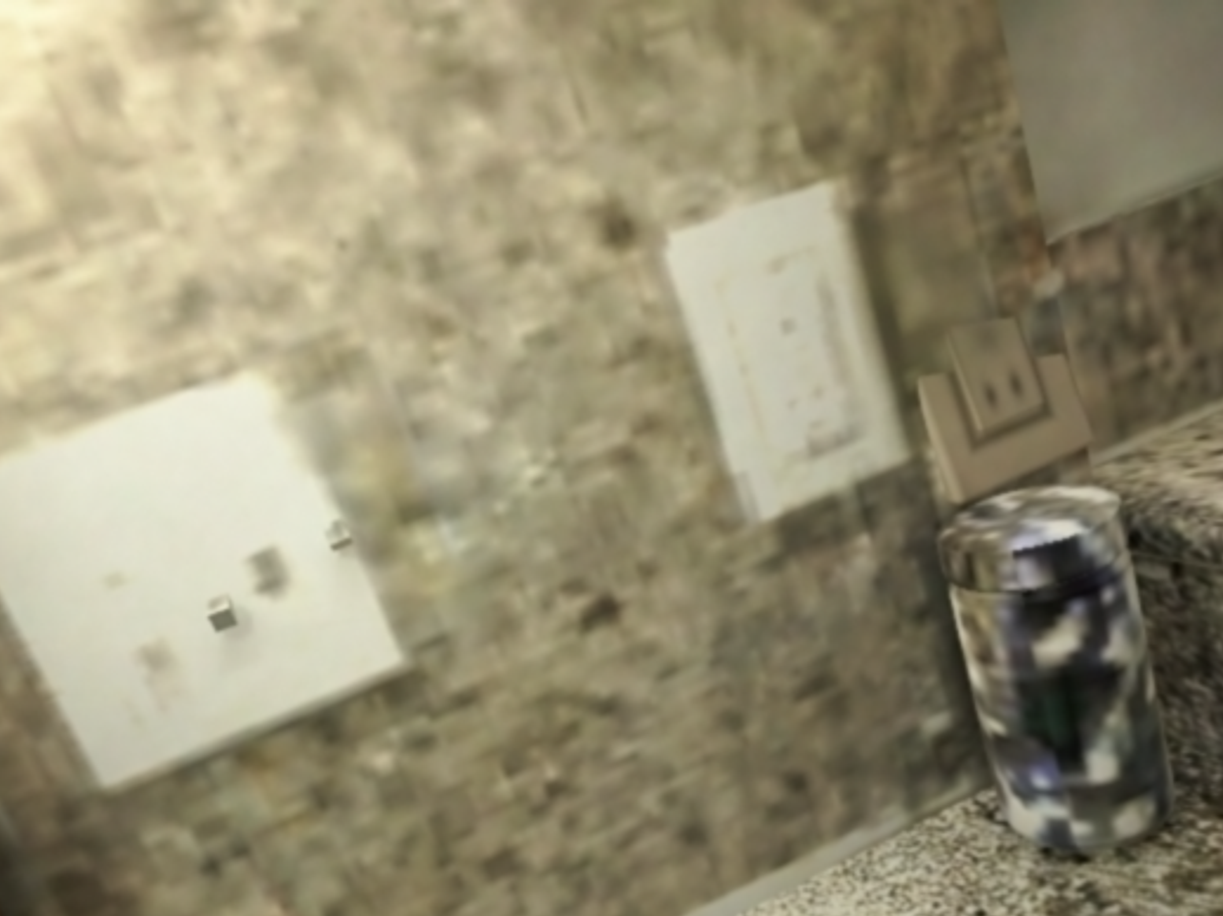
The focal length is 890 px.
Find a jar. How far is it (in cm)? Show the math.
Pixel: (1040, 730)
Edges: (1022, 488), (1095, 851)
Span in pixels = sqrt((1095 - 1022)^2 + (851 - 488)^2) = 370 px
True span: about 14.4 cm
Distance from the camera = focal length * true span / span in pixels = 890 * 14.4 / 370 = 34.6 cm
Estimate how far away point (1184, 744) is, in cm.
39.0
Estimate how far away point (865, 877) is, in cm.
38.1
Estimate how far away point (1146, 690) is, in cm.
33.8
